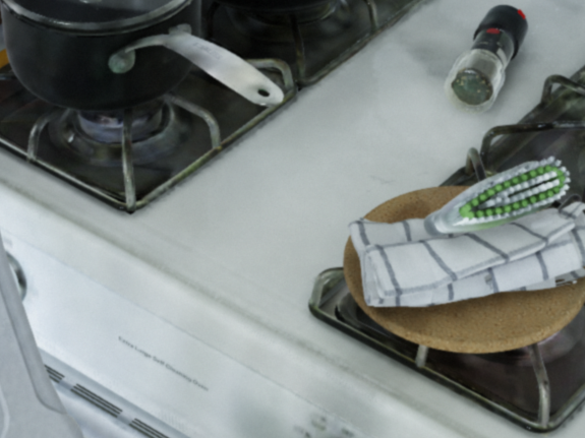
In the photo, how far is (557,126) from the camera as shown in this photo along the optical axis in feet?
5.270

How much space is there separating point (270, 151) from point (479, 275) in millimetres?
287

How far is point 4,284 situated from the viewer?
1107mm

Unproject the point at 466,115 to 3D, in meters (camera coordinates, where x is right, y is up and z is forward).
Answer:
(0.148, 0.088, 1.681)

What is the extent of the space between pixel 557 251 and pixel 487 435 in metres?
0.141

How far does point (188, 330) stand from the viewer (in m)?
1.496

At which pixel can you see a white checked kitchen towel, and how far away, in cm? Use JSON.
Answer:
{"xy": [479, 267], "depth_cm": 138.6}

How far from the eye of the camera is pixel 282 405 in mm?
1463

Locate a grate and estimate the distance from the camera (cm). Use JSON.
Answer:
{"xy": [314, 310], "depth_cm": 147.8}

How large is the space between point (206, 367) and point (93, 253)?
128mm

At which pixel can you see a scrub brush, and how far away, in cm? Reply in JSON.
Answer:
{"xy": [491, 194], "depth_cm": 139.0}

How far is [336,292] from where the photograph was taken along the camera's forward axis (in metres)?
1.505

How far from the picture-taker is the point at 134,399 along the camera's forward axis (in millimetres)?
1560

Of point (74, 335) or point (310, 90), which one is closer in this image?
point (74, 335)

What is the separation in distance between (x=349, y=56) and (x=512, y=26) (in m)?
0.144

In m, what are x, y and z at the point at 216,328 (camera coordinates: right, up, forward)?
(-0.057, -0.082, 1.477)

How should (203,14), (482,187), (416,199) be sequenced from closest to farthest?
(482,187), (416,199), (203,14)

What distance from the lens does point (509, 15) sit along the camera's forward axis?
1725 millimetres

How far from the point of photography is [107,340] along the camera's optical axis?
5.111 feet
